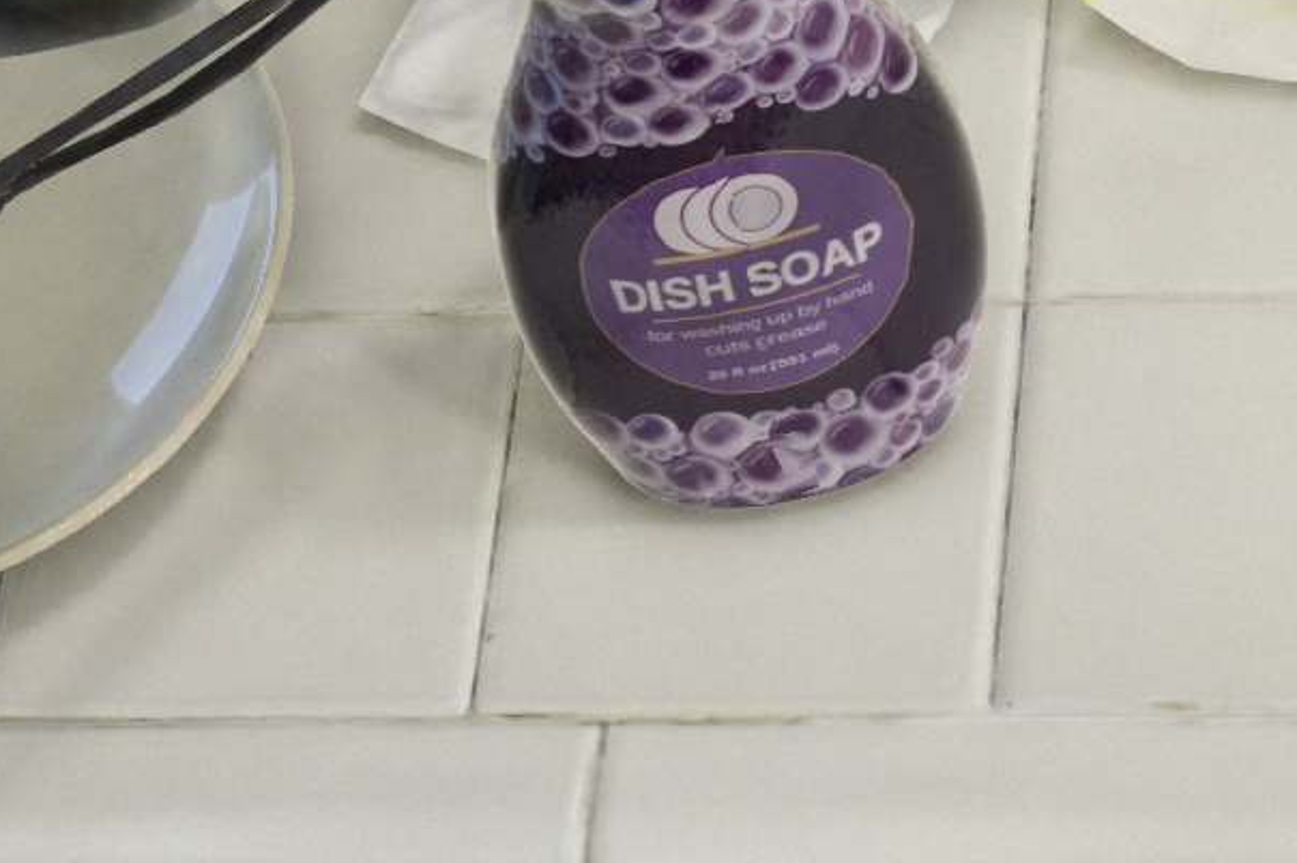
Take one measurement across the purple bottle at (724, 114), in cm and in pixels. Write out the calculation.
True size ≈ 9.7 cm
Edge pixels: (492, 226), (912, 25)
Size in the image = √((912 − 492)² + (226 − 25)²) = 466 px
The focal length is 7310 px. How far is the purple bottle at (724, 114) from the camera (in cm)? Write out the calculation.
Depth = focal length × true size / size in the image = 7310 × 9.7 / 466 = 152.2 cm
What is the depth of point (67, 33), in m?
1.119
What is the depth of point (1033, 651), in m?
1.540
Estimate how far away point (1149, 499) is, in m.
1.560
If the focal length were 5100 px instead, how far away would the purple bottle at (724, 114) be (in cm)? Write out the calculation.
Depth = focal length × true size / size in the image = 5100 × 9.7 / 466 = 106.2 cm
